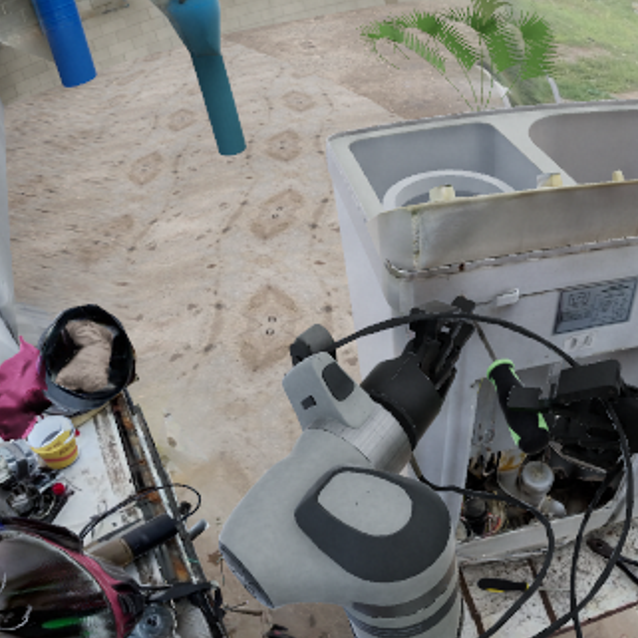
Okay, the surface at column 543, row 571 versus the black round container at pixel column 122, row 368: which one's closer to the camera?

surface at column 543, row 571

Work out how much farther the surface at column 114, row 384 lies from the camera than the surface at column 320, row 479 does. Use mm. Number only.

937

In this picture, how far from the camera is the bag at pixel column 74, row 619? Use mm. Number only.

867

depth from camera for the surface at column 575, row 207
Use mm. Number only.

626

